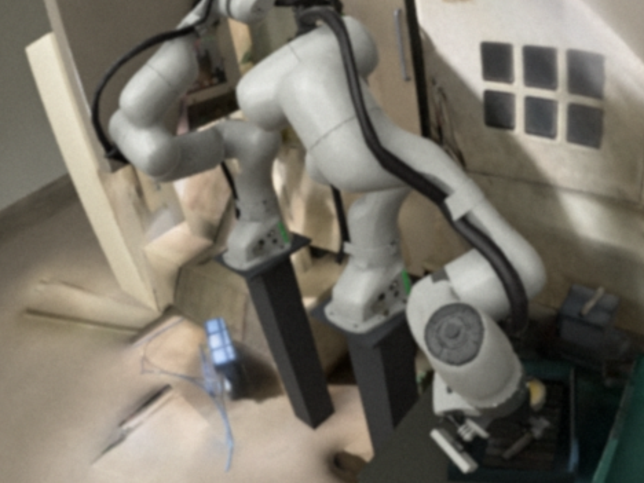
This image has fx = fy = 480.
1. From the camera, how far is the blue box seen at (231, 363)?
a: 360.9 centimeters
b: 190.2 centimeters
b
2. Looking at this photo, what's the depth of the dark grey box seen at (588, 335)?
a: 27.4 centimeters
b: 163.0 centimeters
c: 49.6 centimeters
d: 89.9 centimeters
d
3. From this vantage point, how far off is the spot at (325, 136)?
a: 367.8 centimeters
b: 56.2 centimeters
c: 105.1 centimeters
d: 196.6 centimeters
b
4. Tell me the distance between the camera and the spot at (213, 160).
a: 65.4 centimeters
b: 119.5 centimeters
b
5. distance the blue box seen at (231, 363) and the dark grey box seen at (588, 335)
a: 140.5 centimeters
b: 72.0 centimeters
c: 36.9 centimeters
a
